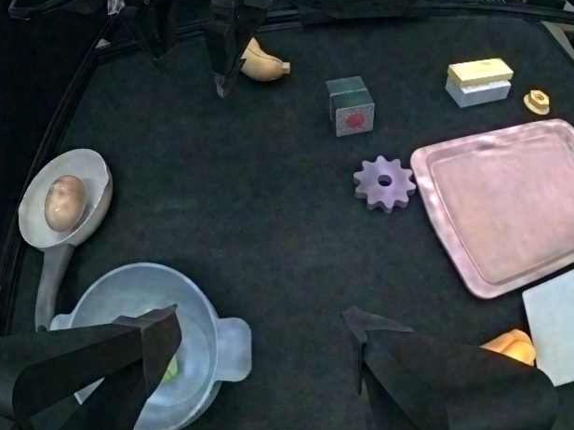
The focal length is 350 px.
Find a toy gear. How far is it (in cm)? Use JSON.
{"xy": [378, 195], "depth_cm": 28.8}
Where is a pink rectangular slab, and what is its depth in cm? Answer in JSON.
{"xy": [505, 211], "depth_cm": 27.6}
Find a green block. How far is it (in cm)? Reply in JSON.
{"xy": [353, 105], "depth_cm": 31.0}
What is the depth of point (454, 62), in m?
0.39
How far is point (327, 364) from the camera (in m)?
0.23
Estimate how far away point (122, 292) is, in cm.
24.1
